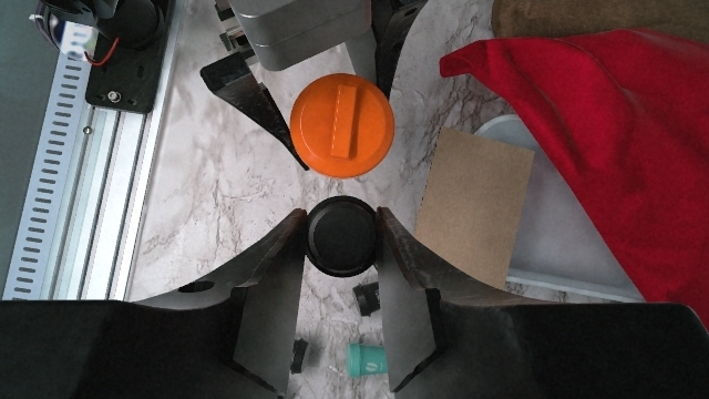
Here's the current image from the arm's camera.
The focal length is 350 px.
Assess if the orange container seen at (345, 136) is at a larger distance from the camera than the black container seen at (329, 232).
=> Yes
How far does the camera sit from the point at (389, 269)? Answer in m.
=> 0.108 metres
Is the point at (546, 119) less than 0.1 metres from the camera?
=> No
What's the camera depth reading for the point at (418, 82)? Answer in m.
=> 0.411 metres
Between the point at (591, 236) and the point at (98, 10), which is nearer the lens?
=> The point at (98, 10)
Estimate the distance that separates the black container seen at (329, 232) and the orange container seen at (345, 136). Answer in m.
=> 0.096 metres
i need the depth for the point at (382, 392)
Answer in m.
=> 0.383 metres
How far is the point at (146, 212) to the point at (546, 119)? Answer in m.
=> 0.424 metres
